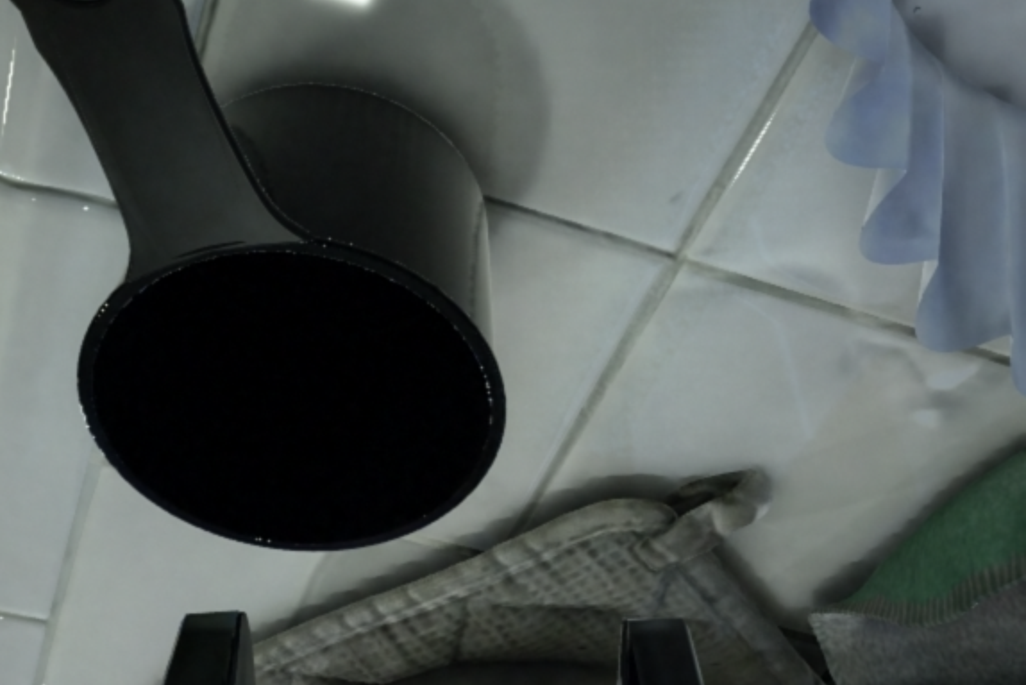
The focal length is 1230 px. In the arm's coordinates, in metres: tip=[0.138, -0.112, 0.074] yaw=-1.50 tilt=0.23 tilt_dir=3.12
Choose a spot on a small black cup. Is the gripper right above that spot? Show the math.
Small black cup: pixel (270, 417)
Where the gripper would land: (456, 92)
Error right in the image ≈ -0.040 m
Error up in the image ≈ -0.064 m
Image right, in the arm's axes = (cos(yaw), sin(yaw)) = (cos(-1.50), sin(-1.50)) = (0.071, -0.997)
Image up, in the arm's axes = (-sin(yaw), cos(yaw)) = (0.997, 0.071)
Move = error right × image right + error up × image up = -0.040 × (0.071, -0.997) + (-0.064) × (0.997, 0.071) = (-0.067, 0.035) m
Goal = tip + move = (0.138, -0.112) + (-0.067, 0.035) = (0.071, -0.077) m
Length of the move = √((-0.067)² + 0.035²) = 0.076 m
Lined up (within 0.02 m)? 0.076 ≥ 0.02, so no
